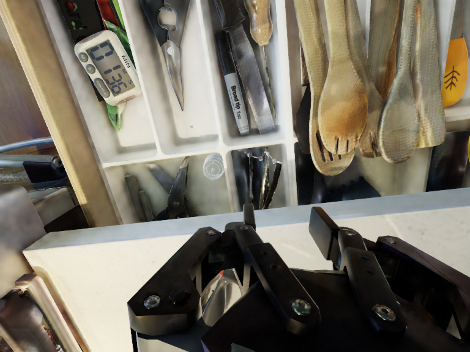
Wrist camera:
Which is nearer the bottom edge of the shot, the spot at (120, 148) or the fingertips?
the fingertips

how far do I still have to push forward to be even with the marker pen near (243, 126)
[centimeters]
around 17.2 cm

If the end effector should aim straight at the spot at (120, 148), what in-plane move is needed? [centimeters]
left: 23.1 cm, up: 2.6 cm

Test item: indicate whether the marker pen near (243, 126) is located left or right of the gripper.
left

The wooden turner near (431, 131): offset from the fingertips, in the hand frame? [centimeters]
right: 21.0 cm, up: 5.9 cm, forward: 12.6 cm

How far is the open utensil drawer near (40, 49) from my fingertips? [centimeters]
around 33.1 cm

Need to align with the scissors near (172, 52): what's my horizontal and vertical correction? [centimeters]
left: 12.7 cm, up: 16.3 cm

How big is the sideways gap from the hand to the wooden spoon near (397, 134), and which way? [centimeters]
right: 16.9 cm

